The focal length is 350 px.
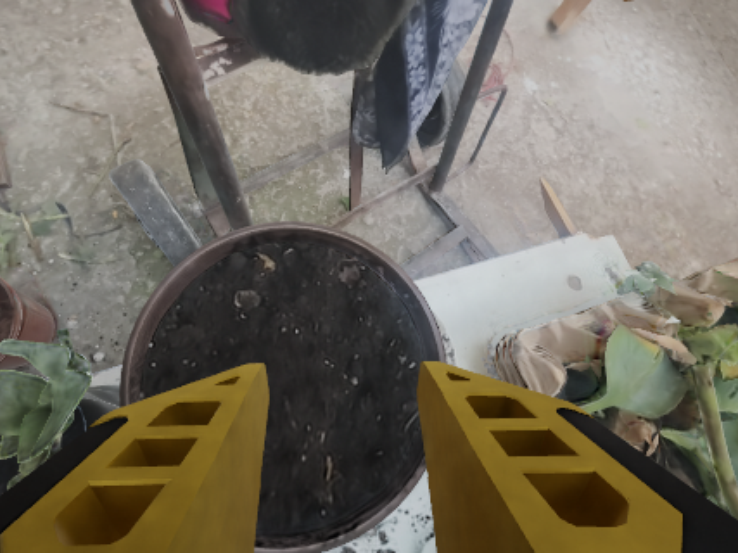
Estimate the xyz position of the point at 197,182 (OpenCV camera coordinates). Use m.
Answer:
(-0.235, -0.128, 0.456)

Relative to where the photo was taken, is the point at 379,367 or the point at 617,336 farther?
the point at 617,336

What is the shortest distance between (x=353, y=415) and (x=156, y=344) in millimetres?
102

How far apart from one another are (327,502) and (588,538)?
0.140 metres

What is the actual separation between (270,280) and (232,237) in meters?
0.030

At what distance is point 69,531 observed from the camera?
0.042m

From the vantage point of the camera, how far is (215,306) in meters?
0.171

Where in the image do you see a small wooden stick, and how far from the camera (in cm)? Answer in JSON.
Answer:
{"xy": [564, 230], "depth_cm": 37.0}

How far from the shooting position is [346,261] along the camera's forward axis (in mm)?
186

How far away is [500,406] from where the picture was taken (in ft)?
0.251

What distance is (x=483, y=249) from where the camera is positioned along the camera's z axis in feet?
2.458

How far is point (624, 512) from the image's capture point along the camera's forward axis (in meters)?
0.046

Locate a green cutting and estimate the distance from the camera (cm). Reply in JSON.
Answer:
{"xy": [23, 400], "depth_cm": 13.1}

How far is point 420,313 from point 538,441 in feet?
0.402

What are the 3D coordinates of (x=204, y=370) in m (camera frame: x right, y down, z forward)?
(-0.080, 0.045, 0.161)

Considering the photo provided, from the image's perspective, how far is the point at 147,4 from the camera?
0.688 ft

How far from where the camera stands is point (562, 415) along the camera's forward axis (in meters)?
0.067

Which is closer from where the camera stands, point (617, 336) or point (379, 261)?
point (379, 261)

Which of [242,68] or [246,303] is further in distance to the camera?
[242,68]
